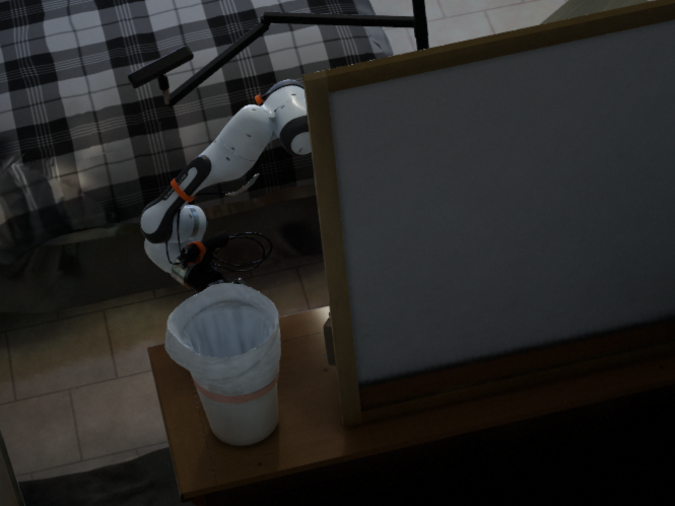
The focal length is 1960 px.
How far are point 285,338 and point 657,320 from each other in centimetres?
88.4

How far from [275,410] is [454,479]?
0.46 metres

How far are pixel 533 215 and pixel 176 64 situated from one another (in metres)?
1.24

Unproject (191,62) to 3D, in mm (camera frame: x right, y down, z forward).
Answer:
(-429, -560, 5748)

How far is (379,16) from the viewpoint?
5150 mm

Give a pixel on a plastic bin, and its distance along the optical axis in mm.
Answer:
(238,419), 4377 mm

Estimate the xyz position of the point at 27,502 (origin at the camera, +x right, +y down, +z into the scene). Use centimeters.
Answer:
(-87.8, 70.8, 553.3)

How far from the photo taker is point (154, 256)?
4836 millimetres

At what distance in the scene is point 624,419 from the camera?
4565 mm

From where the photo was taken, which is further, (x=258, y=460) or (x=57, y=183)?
(x=57, y=183)

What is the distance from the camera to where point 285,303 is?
6039 millimetres

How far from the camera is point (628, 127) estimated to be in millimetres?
3972

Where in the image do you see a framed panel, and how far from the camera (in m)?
(493, 196), 4.030 m

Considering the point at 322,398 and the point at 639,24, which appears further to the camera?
the point at 322,398

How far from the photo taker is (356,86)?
3.71m

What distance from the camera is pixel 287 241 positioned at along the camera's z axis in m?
6.10

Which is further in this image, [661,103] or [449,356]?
[449,356]

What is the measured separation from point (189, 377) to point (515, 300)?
0.84 metres

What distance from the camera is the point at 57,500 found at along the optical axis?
5.53 metres
